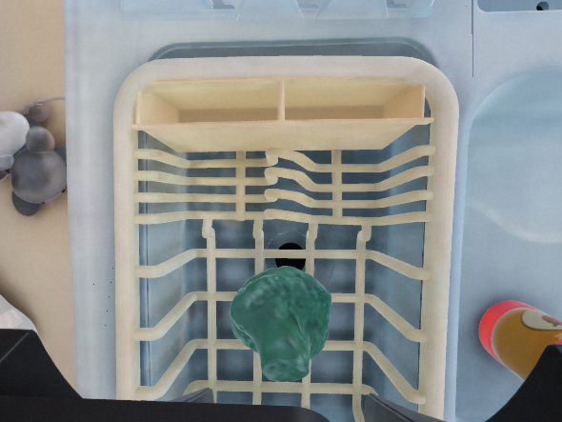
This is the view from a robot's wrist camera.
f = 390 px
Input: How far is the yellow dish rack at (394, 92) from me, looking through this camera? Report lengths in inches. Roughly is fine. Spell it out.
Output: Seven inches.
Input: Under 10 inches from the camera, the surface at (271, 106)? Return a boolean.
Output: True
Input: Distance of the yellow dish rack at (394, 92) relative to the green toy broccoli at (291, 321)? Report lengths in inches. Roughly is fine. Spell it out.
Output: Four inches.
